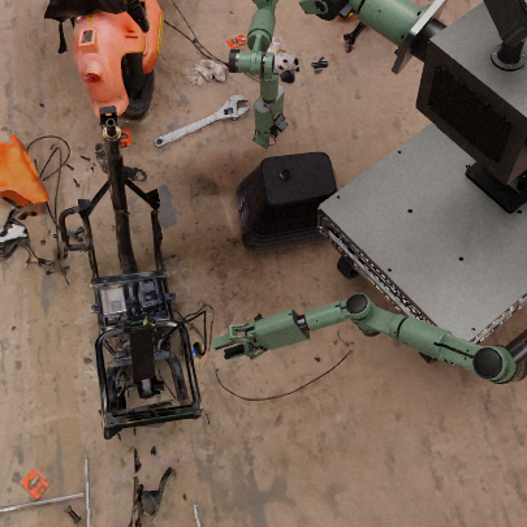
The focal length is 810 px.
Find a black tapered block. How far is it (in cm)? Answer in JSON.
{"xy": [276, 219], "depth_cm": 241.6}
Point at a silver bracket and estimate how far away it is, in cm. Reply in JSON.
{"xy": [7, 243], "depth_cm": 256.5}
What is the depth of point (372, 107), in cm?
280.0
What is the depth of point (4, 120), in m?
2.85
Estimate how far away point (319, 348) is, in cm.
237.1
